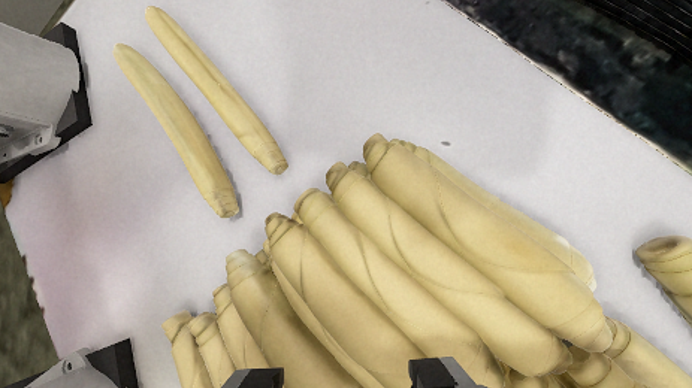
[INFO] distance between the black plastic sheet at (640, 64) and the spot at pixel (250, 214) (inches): 14.0
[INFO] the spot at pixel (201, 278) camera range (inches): 10.3
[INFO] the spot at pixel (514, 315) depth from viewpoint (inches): 4.9
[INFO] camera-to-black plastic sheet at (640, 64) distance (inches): 6.2
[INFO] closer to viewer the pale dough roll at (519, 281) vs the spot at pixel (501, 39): pale dough roll at (519, 281)
